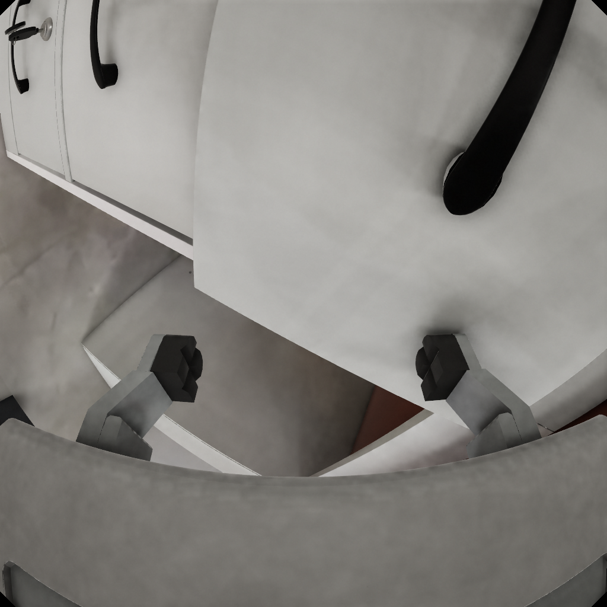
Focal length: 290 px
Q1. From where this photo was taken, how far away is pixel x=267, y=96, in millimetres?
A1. 68

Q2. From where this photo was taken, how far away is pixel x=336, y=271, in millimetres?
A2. 99

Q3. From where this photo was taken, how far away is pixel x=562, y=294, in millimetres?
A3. 65

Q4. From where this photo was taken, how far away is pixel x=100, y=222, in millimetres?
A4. 510

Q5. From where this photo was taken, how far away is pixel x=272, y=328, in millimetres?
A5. 135

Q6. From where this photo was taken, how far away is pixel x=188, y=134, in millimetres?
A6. 121

